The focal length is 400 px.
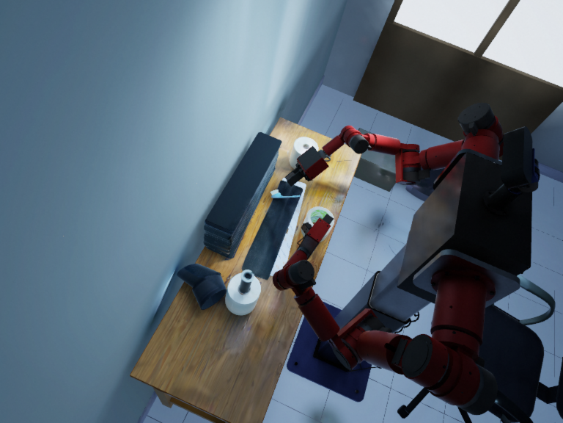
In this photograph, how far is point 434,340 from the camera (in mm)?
818

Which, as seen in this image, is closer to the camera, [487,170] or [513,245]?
[513,245]

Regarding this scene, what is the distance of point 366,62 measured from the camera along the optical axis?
301.3 cm

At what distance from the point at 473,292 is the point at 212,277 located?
0.748 m

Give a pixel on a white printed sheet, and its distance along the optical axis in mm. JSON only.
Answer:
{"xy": [283, 254], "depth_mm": 1465}

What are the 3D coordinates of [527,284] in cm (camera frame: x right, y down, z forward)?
(104.6, 31.0, 169.4)

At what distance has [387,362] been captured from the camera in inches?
35.08

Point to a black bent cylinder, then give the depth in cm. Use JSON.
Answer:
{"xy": [207, 286], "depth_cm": 124.5}

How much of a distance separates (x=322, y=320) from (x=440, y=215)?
0.416 metres

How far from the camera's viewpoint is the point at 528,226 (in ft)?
3.121

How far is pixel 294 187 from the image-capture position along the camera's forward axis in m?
1.638

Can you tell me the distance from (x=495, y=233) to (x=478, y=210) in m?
0.067

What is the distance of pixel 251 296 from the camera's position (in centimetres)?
125.0

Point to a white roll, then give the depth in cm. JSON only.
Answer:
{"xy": [232, 299], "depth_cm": 123.5}

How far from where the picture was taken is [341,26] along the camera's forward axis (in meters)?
2.874

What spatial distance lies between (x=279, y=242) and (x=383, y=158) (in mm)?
1480

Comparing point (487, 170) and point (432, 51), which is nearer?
point (487, 170)

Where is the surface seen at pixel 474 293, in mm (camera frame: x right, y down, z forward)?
(435, 184, 895)

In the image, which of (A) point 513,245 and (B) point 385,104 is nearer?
(A) point 513,245

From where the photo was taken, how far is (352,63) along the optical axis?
306.0 cm
